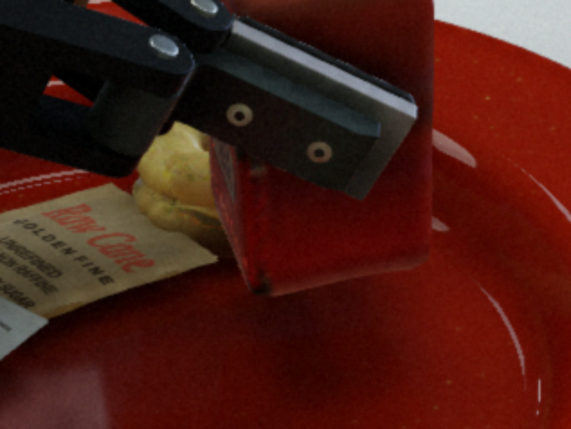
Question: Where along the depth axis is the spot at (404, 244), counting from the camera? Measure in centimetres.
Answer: 45.5

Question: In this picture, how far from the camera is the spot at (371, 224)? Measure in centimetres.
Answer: 45.0

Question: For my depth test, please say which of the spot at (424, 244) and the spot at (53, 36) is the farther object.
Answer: spot at (424, 244)

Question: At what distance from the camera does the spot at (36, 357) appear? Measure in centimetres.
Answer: 47.2

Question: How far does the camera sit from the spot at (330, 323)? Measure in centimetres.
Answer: 47.9

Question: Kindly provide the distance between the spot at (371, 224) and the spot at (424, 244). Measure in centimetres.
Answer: 1.4

